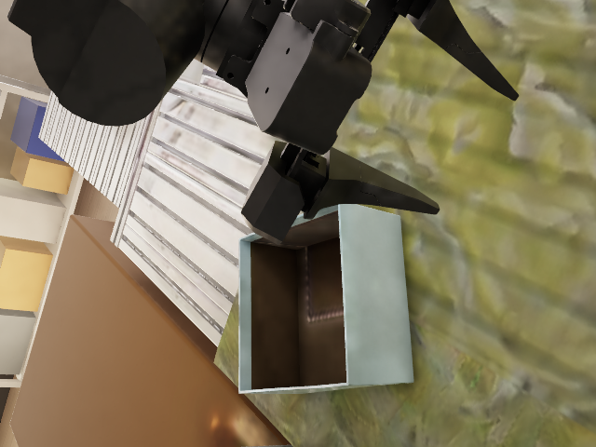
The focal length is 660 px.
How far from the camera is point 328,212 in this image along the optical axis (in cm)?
56.1

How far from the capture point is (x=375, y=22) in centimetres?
34.2

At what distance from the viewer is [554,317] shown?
17.81 inches

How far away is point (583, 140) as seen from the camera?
1.503 feet

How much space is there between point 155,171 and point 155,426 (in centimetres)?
37.5

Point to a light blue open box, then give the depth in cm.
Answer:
[348,261], 52.3 cm

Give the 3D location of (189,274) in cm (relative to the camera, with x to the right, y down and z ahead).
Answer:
(-14.0, 6.6, 85.6)

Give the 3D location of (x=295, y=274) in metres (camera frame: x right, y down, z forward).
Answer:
(-0.002, 0.052, 0.673)

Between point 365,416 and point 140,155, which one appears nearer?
point 365,416

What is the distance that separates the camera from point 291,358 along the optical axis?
64.4 centimetres

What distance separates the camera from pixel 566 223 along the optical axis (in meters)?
0.457

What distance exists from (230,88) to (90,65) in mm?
601

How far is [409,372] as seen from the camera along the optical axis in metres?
0.535

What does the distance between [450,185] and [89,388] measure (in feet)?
2.710

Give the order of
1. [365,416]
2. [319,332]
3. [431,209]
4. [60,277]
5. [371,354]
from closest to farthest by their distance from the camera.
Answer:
[431,209], [371,354], [365,416], [319,332], [60,277]

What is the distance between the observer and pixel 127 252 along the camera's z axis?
101.9 centimetres

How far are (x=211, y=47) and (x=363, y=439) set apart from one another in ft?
1.234

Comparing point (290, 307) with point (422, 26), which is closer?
point (422, 26)
